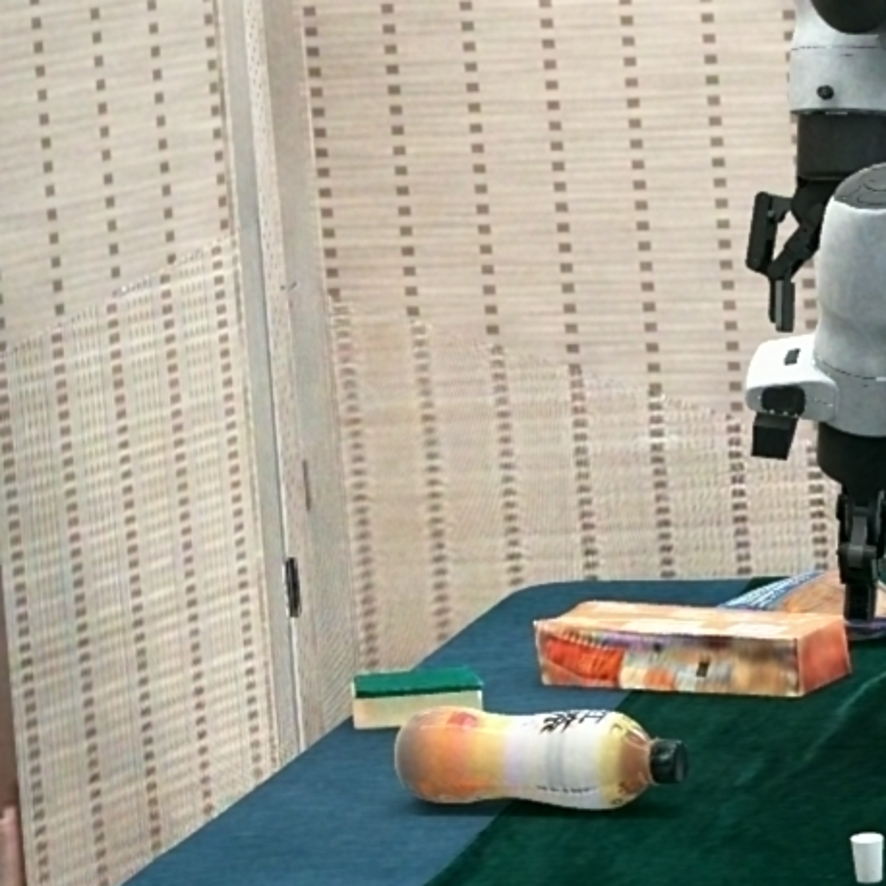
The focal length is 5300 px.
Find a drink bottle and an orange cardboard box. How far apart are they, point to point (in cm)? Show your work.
Drink bottle: at (428, 763), depth ≈ 358.1 cm
Orange cardboard box: at (589, 639), depth ≈ 397.6 cm
Difference in the image plane ≈ 12.4 cm
Depth difference = 397.6 - 358.1 = 39.5 cm
Total distance = √(difference in the image plane² + depth difference²) = √(12.4² + 39.5²) = 41.4 cm
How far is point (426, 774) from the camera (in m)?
3.58
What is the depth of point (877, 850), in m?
3.31
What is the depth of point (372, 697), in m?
3.87
